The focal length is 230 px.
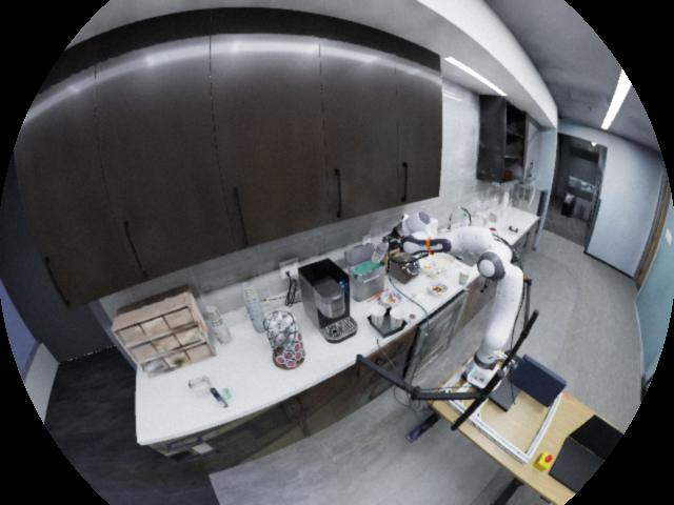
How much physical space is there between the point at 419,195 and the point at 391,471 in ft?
6.197

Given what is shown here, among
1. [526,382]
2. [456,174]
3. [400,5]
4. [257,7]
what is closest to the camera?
[257,7]

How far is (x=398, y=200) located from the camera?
1.267m

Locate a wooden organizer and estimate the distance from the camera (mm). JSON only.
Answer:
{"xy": [172, 321], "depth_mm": 919}

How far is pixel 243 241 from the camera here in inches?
34.66

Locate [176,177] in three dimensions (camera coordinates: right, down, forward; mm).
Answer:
(-552, -259, 645)

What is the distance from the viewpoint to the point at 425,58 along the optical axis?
97.3cm

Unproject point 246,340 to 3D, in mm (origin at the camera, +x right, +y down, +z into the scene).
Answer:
(-523, 511, 1228)

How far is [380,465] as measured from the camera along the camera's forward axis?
113.2 cm

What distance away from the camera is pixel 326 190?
100.1 cm

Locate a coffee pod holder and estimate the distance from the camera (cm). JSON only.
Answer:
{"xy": [283, 356], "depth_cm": 99.9}

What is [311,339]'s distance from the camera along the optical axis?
1.239 metres

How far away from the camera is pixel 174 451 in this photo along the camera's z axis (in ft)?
2.317

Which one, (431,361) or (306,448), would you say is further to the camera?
(431,361)

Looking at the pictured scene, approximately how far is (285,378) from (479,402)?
86.4cm

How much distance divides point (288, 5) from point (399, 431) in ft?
8.338

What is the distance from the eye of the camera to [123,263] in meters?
0.619

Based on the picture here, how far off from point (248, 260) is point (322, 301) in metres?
0.505

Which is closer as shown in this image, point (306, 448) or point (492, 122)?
point (306, 448)

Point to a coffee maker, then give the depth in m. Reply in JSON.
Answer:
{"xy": [333, 295], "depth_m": 1.067}
